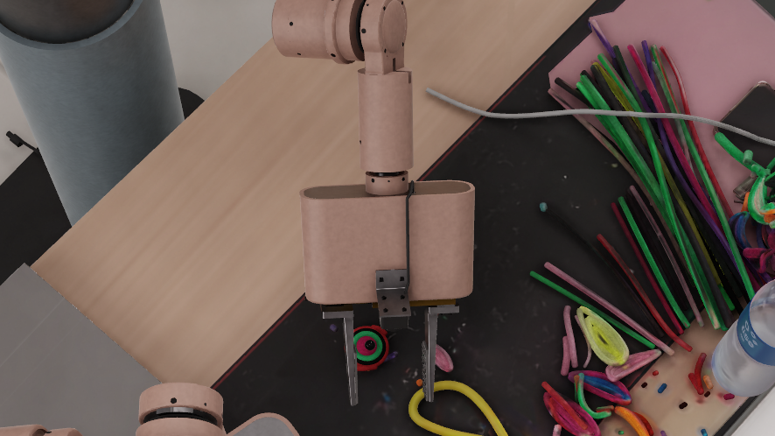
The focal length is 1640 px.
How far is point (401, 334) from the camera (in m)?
1.57
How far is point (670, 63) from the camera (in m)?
1.64
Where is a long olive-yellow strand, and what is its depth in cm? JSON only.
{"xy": [688, 217], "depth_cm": 157.4}
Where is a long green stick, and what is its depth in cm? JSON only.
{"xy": [684, 250], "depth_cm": 155.9}
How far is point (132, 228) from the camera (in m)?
1.60
